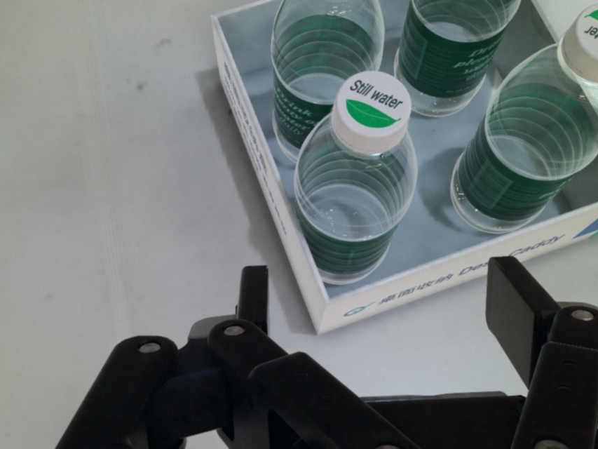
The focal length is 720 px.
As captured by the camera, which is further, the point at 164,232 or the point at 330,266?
the point at 164,232

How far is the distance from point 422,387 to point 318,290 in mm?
110

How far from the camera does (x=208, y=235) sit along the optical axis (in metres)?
0.478

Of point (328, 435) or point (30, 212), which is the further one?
point (30, 212)

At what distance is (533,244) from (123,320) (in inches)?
10.26

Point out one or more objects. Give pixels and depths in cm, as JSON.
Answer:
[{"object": "water bottle", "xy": [543, 115], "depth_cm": 34.7}]

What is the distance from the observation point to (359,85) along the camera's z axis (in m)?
0.300

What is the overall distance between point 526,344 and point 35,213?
384 millimetres

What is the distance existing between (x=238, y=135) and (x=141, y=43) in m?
0.106

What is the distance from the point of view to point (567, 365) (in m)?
0.136

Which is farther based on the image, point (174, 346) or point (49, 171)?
point (49, 171)

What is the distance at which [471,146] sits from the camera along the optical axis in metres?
0.426

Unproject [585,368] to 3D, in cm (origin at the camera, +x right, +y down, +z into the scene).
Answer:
(5.3, 2.7, 13.4)

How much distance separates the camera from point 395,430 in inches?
4.66

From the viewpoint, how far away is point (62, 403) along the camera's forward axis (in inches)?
17.25

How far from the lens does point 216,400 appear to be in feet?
0.519

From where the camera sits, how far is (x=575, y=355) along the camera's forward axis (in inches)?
5.47

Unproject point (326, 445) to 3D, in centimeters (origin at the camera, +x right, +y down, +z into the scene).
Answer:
(0.4, 3.6, 11.8)
